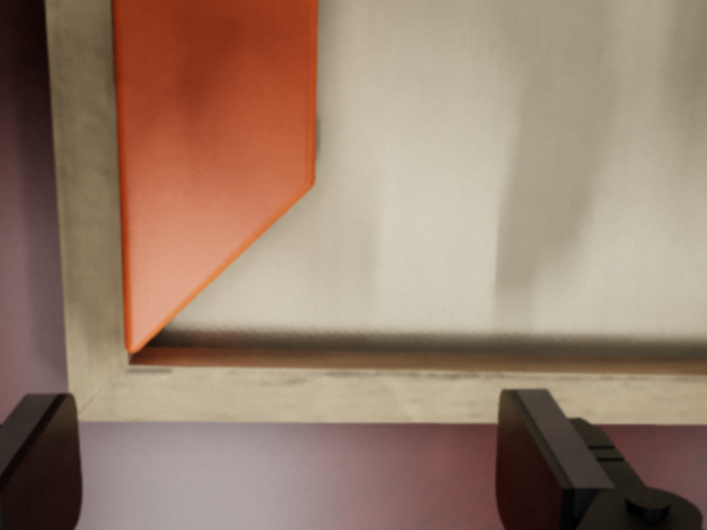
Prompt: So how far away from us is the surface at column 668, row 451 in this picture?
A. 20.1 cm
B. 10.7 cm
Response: A

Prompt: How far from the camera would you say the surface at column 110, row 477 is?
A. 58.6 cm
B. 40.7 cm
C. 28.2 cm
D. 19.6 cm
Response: D

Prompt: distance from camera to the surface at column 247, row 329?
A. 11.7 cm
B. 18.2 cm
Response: B

